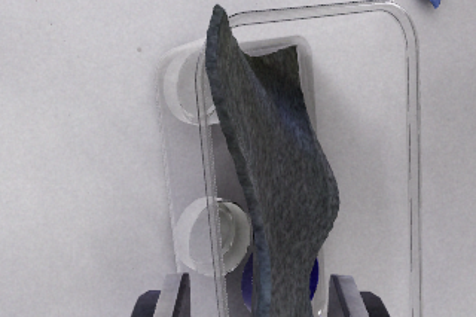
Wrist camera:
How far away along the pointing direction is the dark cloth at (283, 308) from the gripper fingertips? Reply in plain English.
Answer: The approach depth from the fingertips to the dark cloth at (283, 308) is about 6.4 cm.
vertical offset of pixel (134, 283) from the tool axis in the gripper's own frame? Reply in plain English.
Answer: In the tool frame, the vertical correction needed to align with pixel (134, 283) is 2.0 cm down.
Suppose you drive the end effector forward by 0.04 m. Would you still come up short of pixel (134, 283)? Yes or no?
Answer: yes
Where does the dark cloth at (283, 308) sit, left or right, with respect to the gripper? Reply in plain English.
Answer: Horizontally, the dark cloth at (283, 308) is offset from the gripper to the right.
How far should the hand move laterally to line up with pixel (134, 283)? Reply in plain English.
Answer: With respect to the gripper tips, the lateral displacement of pixel (134, 283) is 4.9 cm to the left.
